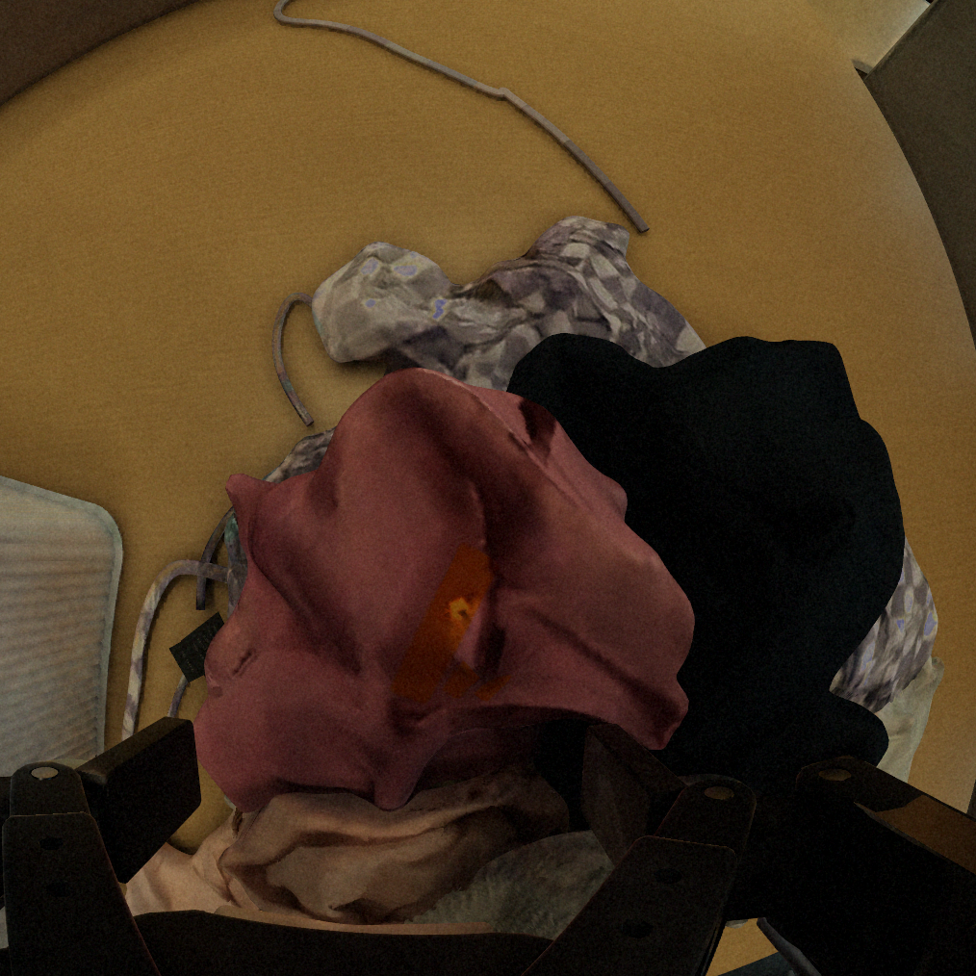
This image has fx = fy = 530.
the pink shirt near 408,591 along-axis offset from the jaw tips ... 2 cm.
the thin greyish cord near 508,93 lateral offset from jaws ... Right: 6 cm.
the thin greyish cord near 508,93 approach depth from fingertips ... 11 cm.
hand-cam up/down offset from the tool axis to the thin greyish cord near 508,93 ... Up: 33 cm.
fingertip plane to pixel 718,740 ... 3 cm.
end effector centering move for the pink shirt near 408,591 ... Right: 0 cm / up: 4 cm.
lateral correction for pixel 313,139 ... Left.
